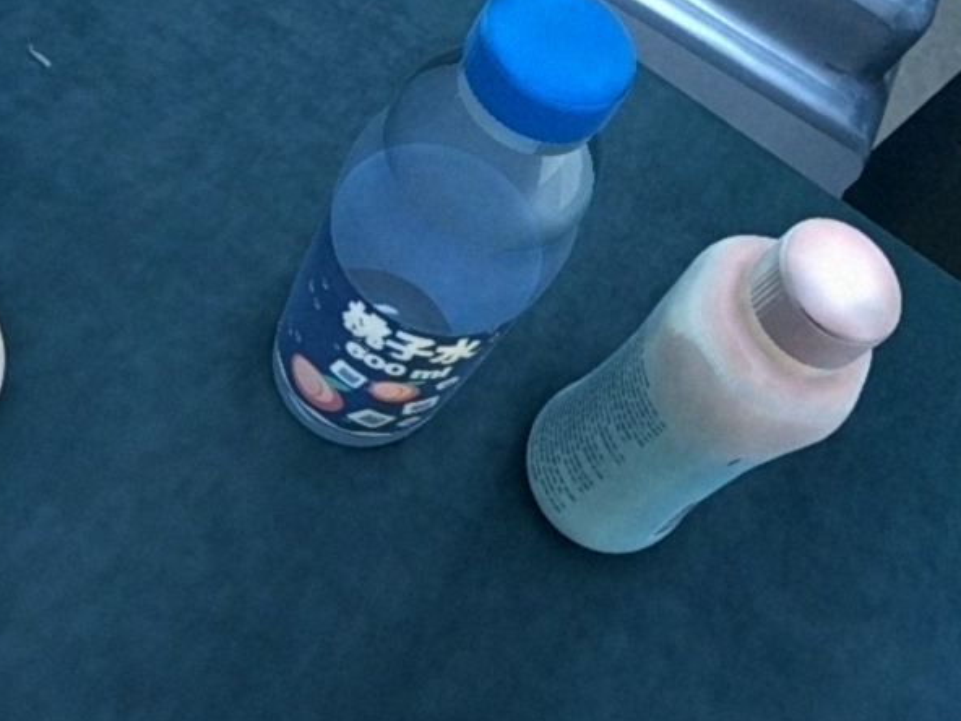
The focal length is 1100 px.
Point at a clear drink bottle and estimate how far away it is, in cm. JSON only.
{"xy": [450, 216], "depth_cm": 27.5}
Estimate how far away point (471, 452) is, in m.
0.422
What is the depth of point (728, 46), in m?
0.670
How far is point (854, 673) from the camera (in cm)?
43.9
